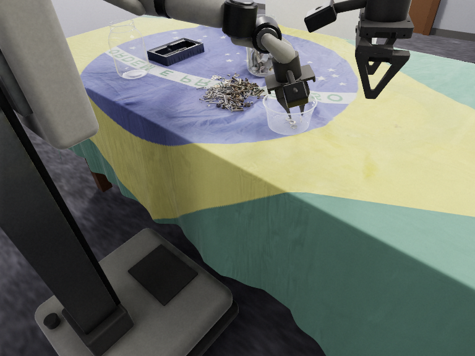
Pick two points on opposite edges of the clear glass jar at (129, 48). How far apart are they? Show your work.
True span ≈ 10.3 cm
Edges: (111, 53), (144, 44)
Apparent span = sqrt((144 - 111)^2 + (53 - 44)^2) = 34 px
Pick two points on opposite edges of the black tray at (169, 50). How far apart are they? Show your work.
True span ≈ 19.4 cm
Edges: (151, 60), (201, 42)
Apparent span = sqrt((201 - 151)^2 + (60 - 42)^2) = 53 px
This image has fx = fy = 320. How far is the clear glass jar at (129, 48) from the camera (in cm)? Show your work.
Depth = focal length * true span / apparent span = 320 * 10.3 / 34 = 96.9 cm
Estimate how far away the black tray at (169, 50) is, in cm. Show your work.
Depth = focal length * true span / apparent span = 320 * 19.4 / 53 = 117.1 cm
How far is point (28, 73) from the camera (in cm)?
49.0
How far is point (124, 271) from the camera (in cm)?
111.2
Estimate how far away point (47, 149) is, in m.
2.09
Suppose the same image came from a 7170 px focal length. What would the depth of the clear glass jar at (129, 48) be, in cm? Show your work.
Depth = focal length * true span / apparent span = 7170 * 10.3 / 34 = 2172.1 cm
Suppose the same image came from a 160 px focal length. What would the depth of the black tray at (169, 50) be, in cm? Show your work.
Depth = focal length * true span / apparent span = 160 * 19.4 / 53 = 58.6 cm
